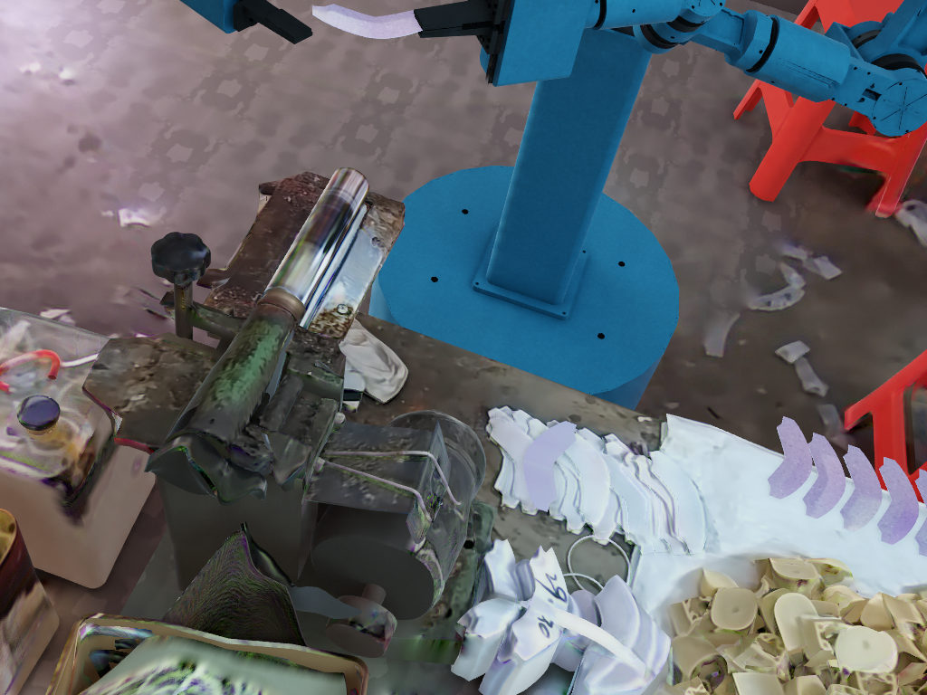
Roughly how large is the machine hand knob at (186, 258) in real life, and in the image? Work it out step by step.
Physical span ≈ 4.3 cm
Edges: (152, 258), (210, 258)
Span in pixels = 210 − 152 = 58 px
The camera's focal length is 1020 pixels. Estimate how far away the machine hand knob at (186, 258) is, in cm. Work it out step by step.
Distance = focal length × physical span ÷ span in pixels = 1020 × 4.3 ÷ 58 = 75.6 cm
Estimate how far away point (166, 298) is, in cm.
82.3
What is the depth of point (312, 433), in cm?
80.1
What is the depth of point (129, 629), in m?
0.771
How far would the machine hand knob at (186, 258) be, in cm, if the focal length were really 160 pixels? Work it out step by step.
Distance = focal length × physical span ÷ span in pixels = 160 × 4.3 ÷ 58 = 11.9 cm
